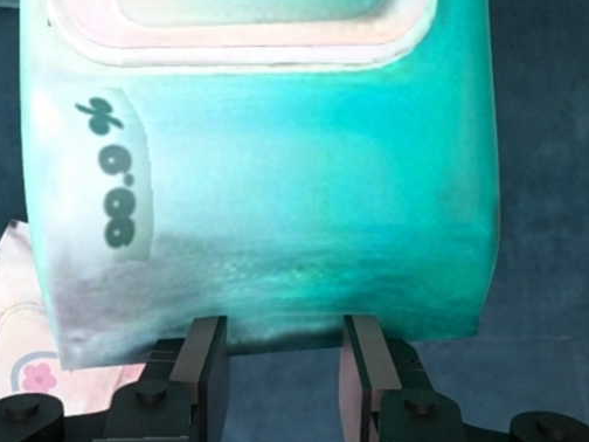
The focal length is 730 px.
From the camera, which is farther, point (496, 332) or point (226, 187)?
point (496, 332)

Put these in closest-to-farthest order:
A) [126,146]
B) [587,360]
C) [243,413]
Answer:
[126,146] < [243,413] < [587,360]

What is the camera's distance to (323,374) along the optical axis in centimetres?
38.2

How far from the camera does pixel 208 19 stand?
0.423ft

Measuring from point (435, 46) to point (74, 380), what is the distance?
0.254m

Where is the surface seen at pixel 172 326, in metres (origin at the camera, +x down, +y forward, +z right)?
(0.021, 0.147, -0.025)

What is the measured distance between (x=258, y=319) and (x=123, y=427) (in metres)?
0.052

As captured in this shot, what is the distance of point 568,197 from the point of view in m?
0.402

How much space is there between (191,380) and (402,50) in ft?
0.233

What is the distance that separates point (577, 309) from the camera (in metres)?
0.401

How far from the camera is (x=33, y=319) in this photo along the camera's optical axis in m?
0.330

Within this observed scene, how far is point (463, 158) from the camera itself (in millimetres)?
141

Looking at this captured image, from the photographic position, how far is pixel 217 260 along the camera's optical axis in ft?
0.443

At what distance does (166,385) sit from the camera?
117 millimetres

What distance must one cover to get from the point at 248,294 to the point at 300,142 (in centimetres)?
3.4

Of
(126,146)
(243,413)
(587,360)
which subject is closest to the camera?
(126,146)

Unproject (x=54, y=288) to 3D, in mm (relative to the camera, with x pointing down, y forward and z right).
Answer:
(12, 130, -43)

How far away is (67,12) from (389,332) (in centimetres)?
9.0

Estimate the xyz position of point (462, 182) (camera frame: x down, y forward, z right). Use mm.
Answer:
(-7, 141, 32)

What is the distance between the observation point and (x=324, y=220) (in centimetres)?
13.6

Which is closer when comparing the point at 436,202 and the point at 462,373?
the point at 436,202

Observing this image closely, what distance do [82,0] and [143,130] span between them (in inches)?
0.98

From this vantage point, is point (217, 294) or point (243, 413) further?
point (243, 413)
